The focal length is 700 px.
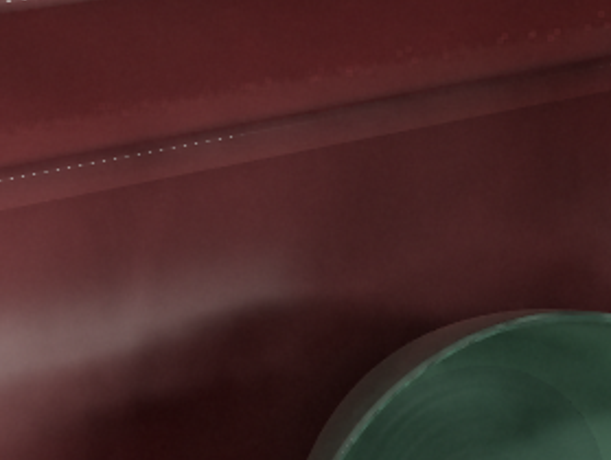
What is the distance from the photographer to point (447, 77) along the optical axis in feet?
0.586

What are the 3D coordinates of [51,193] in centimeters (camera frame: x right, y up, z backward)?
(-6.3, 0.9, -17.5)

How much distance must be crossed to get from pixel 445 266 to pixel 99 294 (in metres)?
0.092

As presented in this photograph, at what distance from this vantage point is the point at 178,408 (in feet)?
0.596

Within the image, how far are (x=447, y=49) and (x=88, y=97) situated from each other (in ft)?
0.241

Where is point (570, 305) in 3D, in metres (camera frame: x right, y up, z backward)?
(0.076, -0.021, -0.200)

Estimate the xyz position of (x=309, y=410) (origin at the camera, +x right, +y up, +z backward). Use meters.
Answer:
(0.001, -0.048, -0.187)

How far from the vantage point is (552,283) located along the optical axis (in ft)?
0.653

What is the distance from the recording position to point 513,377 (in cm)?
18.8

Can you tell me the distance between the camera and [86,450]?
7.01 inches

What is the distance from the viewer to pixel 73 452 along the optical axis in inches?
6.99

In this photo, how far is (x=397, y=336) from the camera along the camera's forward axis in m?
0.191

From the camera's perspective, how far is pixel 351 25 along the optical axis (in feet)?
0.369

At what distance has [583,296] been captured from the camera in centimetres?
20.1

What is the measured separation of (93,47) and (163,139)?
8.1 cm
